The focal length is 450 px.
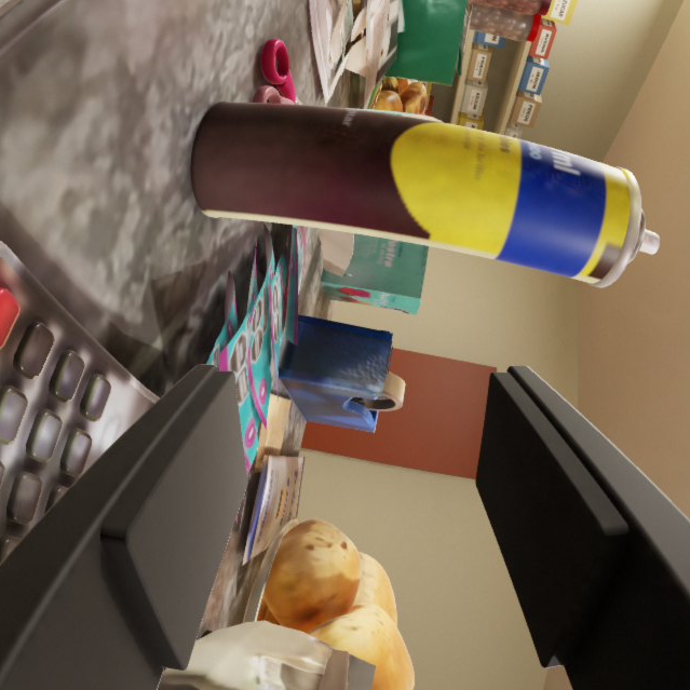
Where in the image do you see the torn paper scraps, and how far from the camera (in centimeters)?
(383, 41), 50.6 centimeters

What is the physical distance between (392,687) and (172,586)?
1.332ft

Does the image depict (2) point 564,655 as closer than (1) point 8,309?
Yes

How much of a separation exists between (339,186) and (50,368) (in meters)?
0.13

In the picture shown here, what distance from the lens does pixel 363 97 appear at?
0.49m

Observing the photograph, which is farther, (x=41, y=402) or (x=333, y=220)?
(x=333, y=220)

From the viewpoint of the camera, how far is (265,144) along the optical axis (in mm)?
180

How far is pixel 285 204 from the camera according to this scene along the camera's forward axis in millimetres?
194

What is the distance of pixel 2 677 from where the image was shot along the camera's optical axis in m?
0.02

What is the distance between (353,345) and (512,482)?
37.6 cm

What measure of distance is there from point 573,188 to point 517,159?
27 millimetres

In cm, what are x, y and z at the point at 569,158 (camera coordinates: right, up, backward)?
(9.9, 8.6, -17.2)

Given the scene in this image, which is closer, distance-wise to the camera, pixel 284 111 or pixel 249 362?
pixel 284 111

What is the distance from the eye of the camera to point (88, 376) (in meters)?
0.12

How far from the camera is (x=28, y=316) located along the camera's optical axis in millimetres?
94

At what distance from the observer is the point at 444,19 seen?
520mm

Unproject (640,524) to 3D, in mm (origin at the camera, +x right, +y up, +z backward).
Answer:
(26, -16, -31)

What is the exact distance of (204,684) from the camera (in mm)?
160
